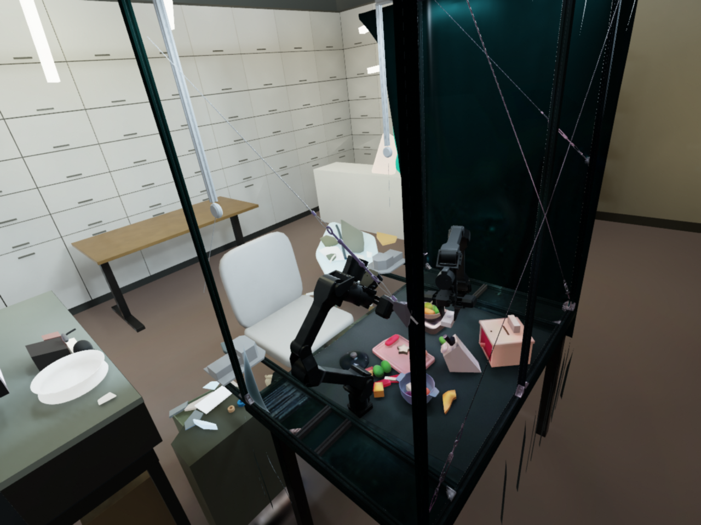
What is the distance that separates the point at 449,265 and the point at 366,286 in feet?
1.186

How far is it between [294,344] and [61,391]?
0.797 meters

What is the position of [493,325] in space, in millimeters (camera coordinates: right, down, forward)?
(550, 242, 1435)

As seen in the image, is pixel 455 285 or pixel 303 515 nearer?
pixel 455 285

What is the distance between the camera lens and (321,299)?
3.265 ft

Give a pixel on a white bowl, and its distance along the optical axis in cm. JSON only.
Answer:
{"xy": [53, 389], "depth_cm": 126.3}

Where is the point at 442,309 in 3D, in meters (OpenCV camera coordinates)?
(0.347, 0.178, 1.401)

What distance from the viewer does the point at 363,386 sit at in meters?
1.196

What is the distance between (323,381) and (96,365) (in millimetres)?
887

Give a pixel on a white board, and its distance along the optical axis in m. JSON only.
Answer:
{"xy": [207, 406], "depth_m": 1.643}

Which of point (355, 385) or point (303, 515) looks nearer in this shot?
point (355, 385)

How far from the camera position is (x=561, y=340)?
5.446ft

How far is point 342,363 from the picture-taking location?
147.7 cm

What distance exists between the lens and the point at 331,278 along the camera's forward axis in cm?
100.4

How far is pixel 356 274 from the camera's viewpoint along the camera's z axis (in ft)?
3.433

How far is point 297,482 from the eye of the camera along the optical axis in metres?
1.454

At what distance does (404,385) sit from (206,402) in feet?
3.032

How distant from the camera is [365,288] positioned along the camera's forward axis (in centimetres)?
108.4

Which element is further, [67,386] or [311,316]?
[67,386]

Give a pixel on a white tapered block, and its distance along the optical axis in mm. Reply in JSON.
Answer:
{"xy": [460, 356], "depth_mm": 1343}
